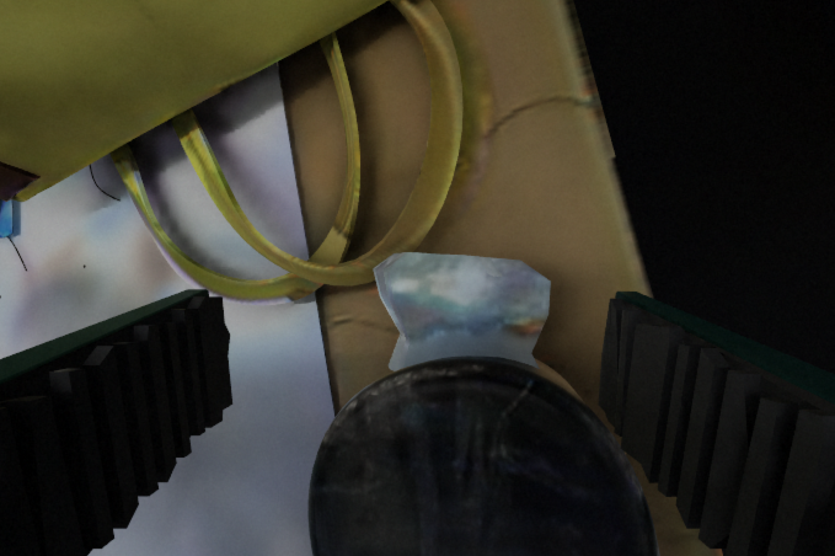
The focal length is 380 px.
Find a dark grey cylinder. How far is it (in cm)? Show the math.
Position in the image: (443, 442)
Opposite edges: (323, 437), (614, 437)
Span in pixels = 614 - 323 = 291 px
Physical span ≈ 8.6 cm
Distance = focal length · physical span / span in pixels = 380 · 8.6 / 291 = 11.2 cm
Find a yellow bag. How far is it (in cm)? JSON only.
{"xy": [49, 41], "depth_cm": 14.3}
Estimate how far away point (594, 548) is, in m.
0.098
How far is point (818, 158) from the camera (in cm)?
75.7
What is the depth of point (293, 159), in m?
0.206
